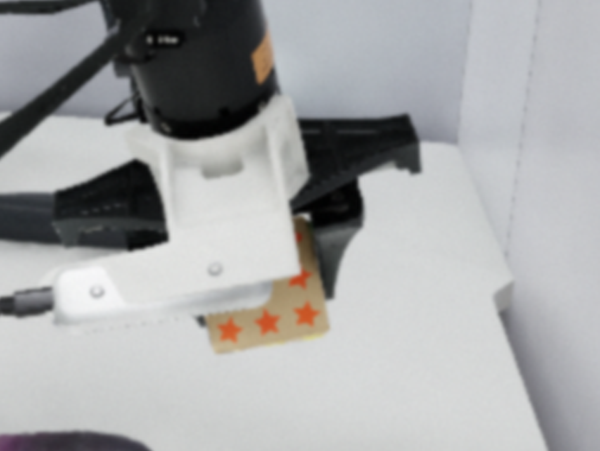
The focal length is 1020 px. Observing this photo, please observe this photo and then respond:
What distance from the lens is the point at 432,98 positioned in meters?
1.279

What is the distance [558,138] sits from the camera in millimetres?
800

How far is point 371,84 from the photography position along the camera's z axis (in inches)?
50.17

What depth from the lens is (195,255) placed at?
1.243ft

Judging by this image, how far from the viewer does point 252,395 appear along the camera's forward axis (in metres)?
0.709

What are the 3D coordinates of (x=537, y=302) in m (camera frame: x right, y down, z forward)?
(0.185, 0.060, 0.845)

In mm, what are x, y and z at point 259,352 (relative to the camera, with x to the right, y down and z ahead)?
(-31, 93, 765)

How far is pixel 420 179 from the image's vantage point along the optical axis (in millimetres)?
1163

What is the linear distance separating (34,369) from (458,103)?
0.728 m

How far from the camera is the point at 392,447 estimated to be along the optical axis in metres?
0.668

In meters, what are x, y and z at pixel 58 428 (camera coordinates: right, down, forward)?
(-0.155, 0.129, 0.649)

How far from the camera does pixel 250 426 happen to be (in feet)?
2.211

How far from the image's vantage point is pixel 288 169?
42.9 centimetres
